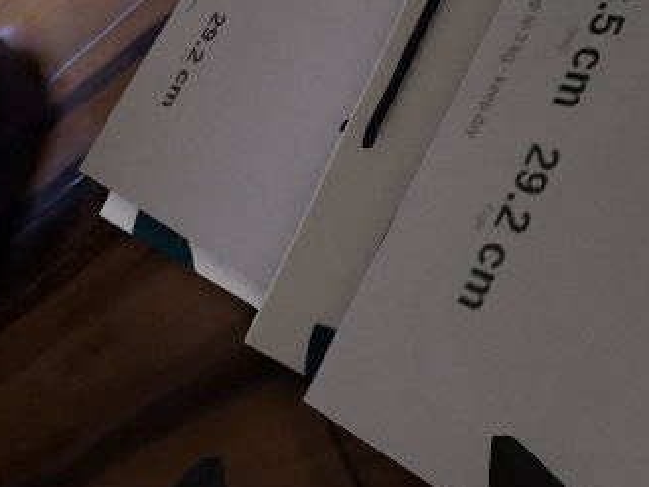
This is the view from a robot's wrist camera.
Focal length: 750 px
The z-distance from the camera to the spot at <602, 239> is 178 mm.
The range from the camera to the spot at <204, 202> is 282 mm.
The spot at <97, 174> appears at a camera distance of 329 mm.
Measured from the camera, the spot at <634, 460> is 158 mm away.
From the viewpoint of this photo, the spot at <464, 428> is 182 mm away.
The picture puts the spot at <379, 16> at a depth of 263 mm.
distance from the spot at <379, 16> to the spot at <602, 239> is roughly 126 mm
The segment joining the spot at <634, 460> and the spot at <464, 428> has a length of 39 mm.
